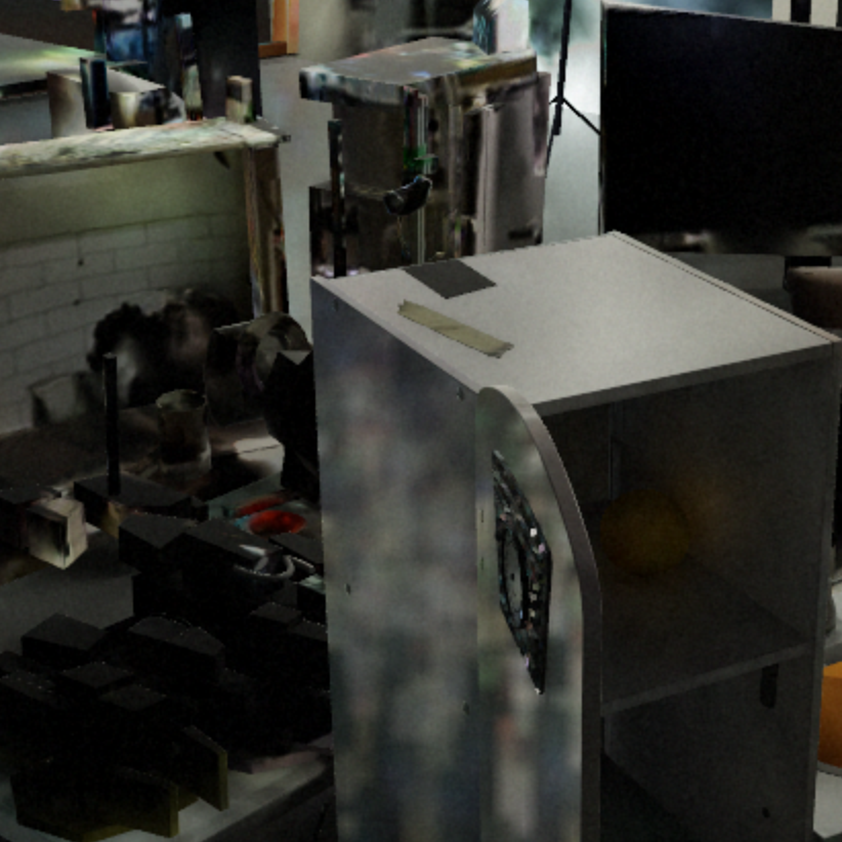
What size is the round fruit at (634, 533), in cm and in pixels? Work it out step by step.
True span ≈ 6.6 cm
Endpoints: (600, 533), (689, 533)
Apparent span = 689 − 600 = 89 px
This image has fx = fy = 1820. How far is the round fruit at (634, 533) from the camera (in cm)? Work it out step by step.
Distance = focal length × true span ÷ apparent span = 1820 × 6.6 ÷ 89 = 135.0 cm
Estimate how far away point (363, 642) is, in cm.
134.3
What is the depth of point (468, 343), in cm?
118.0
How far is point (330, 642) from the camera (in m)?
1.407
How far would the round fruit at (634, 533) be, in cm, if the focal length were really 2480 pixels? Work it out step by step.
Distance = focal length × true span ÷ apparent span = 2480 × 6.6 ÷ 89 = 183.9 cm
